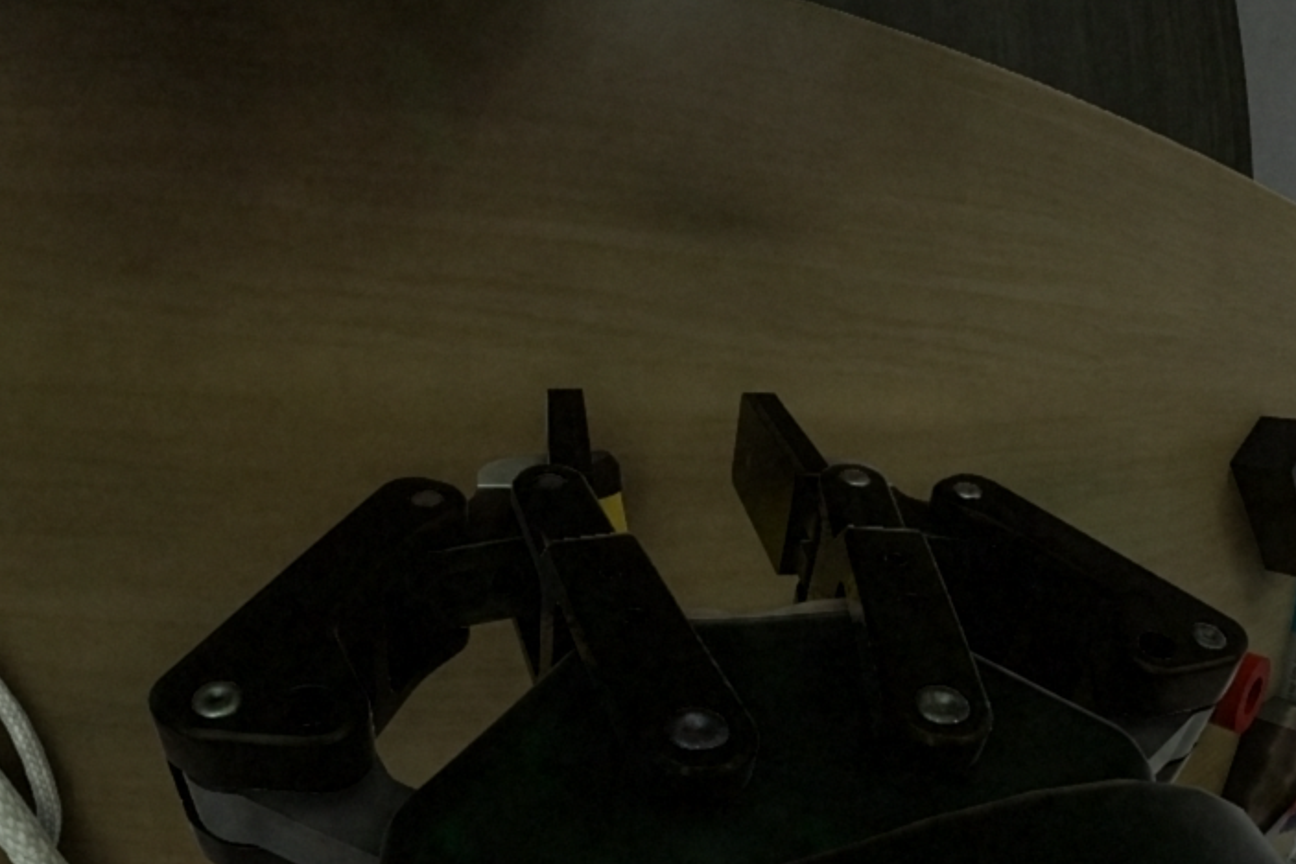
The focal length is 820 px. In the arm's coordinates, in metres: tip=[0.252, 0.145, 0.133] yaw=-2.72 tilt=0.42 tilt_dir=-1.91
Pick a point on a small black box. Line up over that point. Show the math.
Small black box: pixel (1278, 454)
Spot straight below the gripper: (592, 411)
Offset right in the picture ≈ 0.383 m
Offset up in the picture ≈ -0.041 m
Picture right, in the arm's axes = (cos(yaw), sin(yaw)) = (cos(-2.72), sin(-2.72)) = (-0.912, -0.409)
Picture up, in the arm's axes = (-sin(yaw), cos(yaw)) = (0.409, -0.912)
Move = offset right × picture right + offset up × picture up = 0.383 × (-0.912, -0.409) + (-0.041) × (0.409, -0.912) = (-0.366, -0.119) m
Target = tip + move = (0.252, 0.145) + (-0.366, -0.119) = (-0.114, 0.026) m
Length of the move = √((-0.366)² + (-0.119)²) = 0.385 m
Lined up to begin with (within 0.02 m)? 0.385 ≥ 0.02, so no
